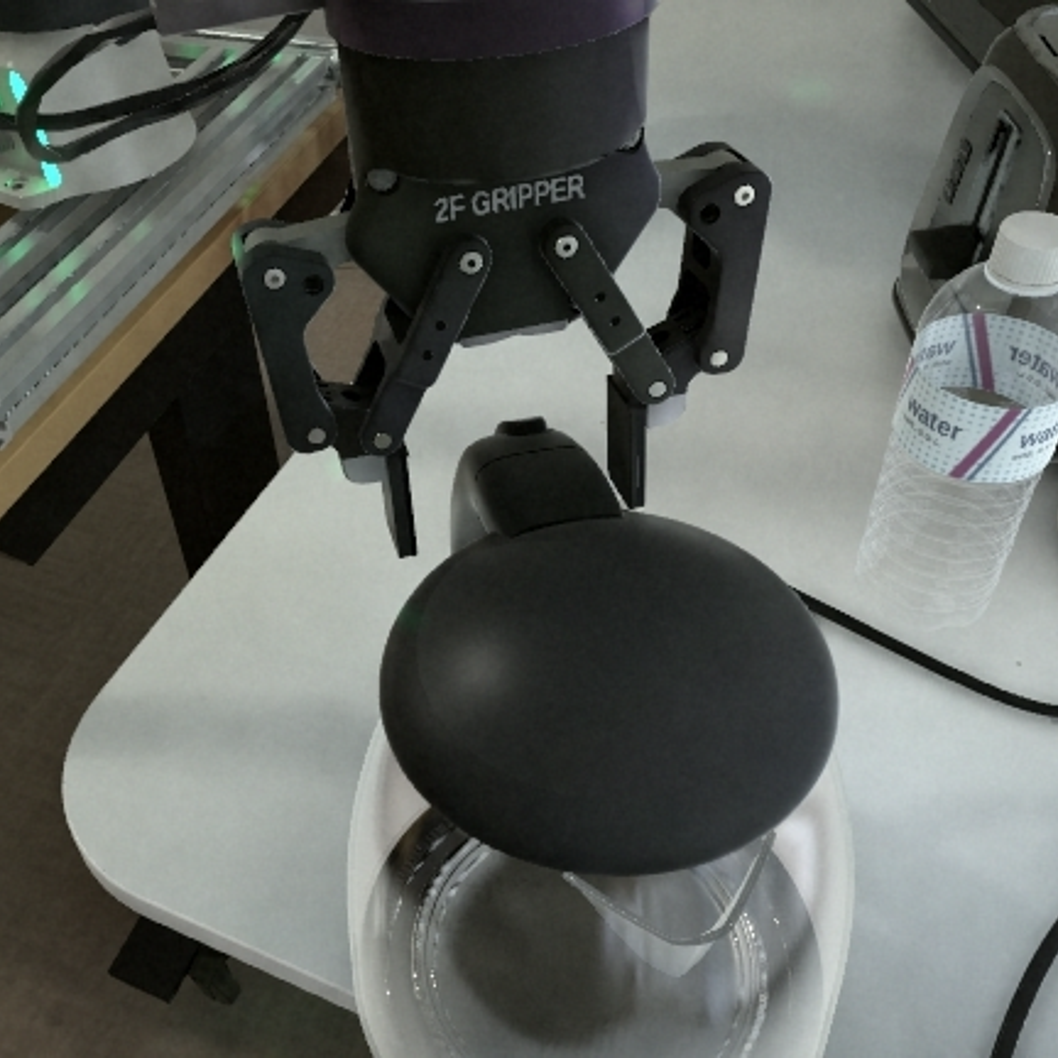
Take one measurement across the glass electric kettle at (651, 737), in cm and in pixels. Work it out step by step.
Physical size ≈ 11.8 cm
Edges: (372, 737), (836, 737)
Apparent size = 836 − 372 = 464 px
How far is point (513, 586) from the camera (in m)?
0.30
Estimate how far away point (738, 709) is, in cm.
27.7
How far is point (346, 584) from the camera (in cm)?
60.9
